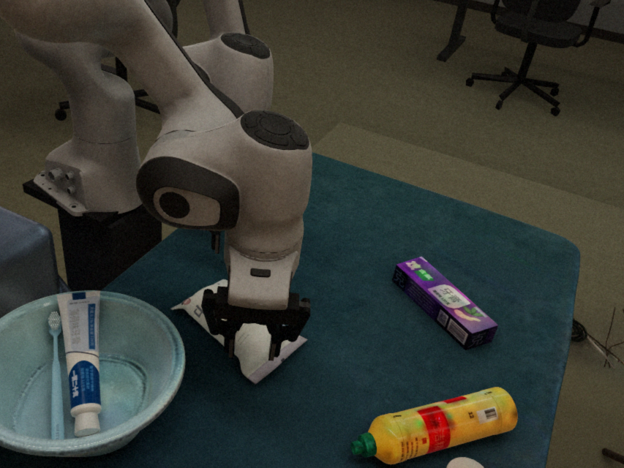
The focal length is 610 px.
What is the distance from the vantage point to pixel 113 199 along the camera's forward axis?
1128 mm

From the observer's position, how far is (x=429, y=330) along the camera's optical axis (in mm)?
1008

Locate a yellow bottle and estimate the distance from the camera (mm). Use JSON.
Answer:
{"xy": [404, 426], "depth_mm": 771}

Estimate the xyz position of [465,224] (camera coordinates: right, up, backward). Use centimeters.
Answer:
(31.9, 1.9, -128.6)

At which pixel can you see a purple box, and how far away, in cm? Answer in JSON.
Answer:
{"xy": [465, 325], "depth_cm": 97.2}

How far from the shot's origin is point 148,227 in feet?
4.035

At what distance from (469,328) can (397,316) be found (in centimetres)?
12.0

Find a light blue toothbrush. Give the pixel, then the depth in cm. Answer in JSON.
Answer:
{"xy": [55, 385], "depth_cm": 77.8}

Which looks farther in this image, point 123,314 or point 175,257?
point 175,257

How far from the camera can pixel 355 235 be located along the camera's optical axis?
1.202 meters

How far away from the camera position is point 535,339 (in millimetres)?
1025

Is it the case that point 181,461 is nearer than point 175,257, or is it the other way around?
point 181,461

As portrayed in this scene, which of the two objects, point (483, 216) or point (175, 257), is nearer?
point (175, 257)

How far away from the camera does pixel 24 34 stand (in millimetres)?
536

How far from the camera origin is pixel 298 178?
0.607 metres

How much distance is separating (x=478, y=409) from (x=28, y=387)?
1.956 feet

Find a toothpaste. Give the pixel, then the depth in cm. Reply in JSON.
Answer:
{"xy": [86, 398], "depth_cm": 75.4}

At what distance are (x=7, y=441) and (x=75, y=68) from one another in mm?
582

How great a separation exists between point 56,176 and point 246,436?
62.8 cm

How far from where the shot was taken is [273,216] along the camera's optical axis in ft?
2.040

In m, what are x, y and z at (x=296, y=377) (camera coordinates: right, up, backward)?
(-0.022, -0.209, -0.890)
